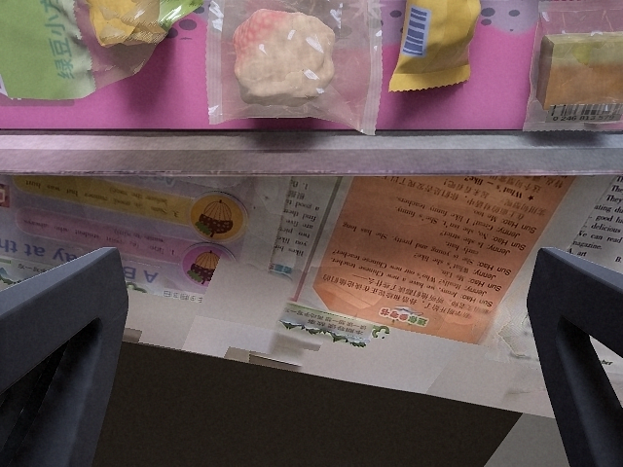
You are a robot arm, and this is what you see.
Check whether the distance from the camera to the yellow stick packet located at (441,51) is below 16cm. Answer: no
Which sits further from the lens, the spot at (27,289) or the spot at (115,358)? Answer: the spot at (115,358)
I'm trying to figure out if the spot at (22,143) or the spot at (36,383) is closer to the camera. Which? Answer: the spot at (22,143)
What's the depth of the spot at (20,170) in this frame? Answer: 24cm
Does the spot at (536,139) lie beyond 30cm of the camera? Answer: no
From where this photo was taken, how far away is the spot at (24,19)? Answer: 23cm
